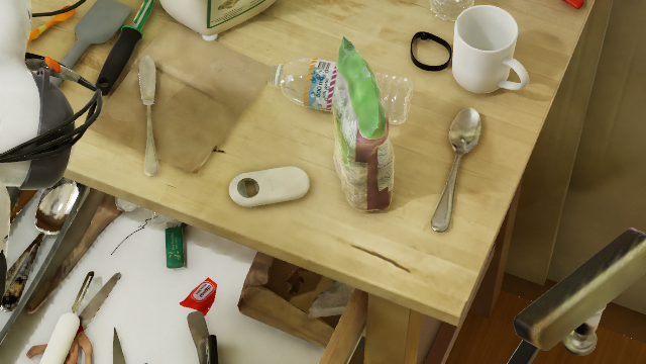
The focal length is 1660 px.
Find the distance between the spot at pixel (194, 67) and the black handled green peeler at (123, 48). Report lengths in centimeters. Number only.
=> 10
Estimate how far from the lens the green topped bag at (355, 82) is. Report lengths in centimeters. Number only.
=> 199
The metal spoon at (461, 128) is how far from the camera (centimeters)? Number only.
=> 218
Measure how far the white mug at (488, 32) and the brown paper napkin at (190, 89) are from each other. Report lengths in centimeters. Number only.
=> 41
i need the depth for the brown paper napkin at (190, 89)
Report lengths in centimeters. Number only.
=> 221
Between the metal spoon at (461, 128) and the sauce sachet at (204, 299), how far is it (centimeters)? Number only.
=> 42
